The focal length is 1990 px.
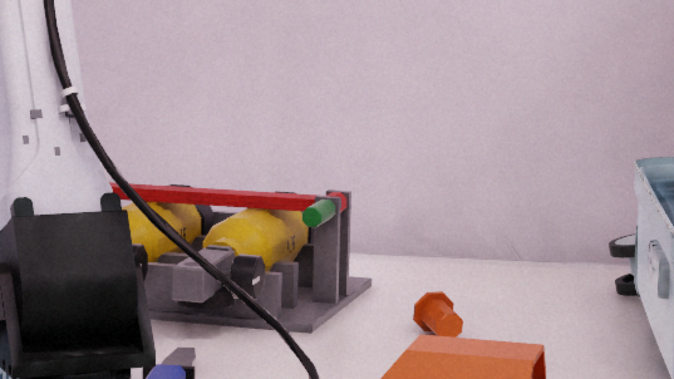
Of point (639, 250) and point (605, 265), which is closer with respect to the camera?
point (639, 250)

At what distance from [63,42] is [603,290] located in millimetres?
742

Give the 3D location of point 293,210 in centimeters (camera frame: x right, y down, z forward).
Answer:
(-3.6, 1.7, 163.0)

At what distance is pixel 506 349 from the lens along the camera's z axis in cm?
120.7

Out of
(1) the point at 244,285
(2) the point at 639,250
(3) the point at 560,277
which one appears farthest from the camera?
(3) the point at 560,277

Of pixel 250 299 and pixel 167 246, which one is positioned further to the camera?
pixel 167 246

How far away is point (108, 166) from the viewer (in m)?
1.109

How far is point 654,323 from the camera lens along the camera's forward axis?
1.476 meters

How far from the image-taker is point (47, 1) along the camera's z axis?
44.91 inches

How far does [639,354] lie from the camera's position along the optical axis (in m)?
1.512

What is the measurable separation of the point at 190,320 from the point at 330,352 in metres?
0.139

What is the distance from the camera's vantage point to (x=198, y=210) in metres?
1.721

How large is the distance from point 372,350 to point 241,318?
0.121m

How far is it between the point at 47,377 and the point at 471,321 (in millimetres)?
579

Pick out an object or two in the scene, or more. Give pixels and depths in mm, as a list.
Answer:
- plug (444, 321): 1532 mm
- pin (311, 217): 1570 mm
- rack (290, 291): 1598 mm

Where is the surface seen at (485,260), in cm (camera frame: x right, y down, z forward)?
(14.0, 6.7, 187.8)

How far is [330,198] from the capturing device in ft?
5.287

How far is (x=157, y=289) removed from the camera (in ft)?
5.181
